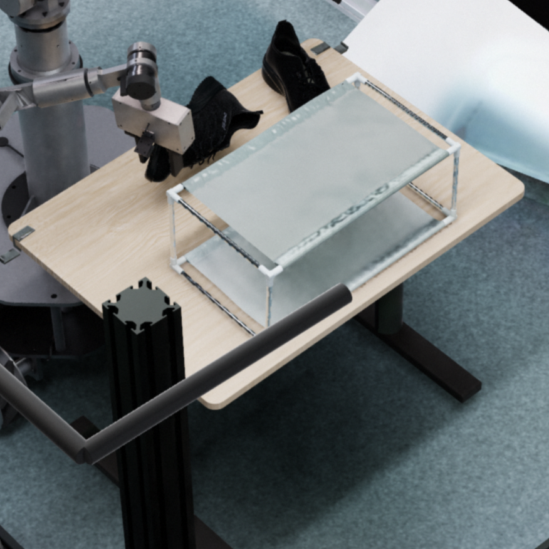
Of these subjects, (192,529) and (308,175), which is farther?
(308,175)

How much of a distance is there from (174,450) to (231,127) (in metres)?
1.866

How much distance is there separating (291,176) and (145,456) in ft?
5.390

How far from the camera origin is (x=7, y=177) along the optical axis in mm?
5055

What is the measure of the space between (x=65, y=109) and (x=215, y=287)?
1.834ft

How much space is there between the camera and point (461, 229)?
14.742 feet

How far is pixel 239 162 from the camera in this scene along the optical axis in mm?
4349

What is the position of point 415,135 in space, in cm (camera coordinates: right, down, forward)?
(25.7, -25.4, 438.9)

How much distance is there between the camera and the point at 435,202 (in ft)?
14.852

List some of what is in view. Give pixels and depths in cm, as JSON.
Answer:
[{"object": "black sneaker", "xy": [207, 116], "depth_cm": 449.1}]

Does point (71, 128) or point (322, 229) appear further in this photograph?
point (71, 128)

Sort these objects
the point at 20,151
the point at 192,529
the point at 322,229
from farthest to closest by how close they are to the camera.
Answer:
the point at 20,151 → the point at 322,229 → the point at 192,529

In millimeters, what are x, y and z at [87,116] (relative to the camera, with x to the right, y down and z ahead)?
(-402, -340, 5178)

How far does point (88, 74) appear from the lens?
4188 millimetres

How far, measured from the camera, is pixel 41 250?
14.675ft

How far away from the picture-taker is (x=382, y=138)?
4.384 meters

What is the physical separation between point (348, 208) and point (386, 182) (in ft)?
0.306

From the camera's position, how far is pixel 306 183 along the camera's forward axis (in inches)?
169.80
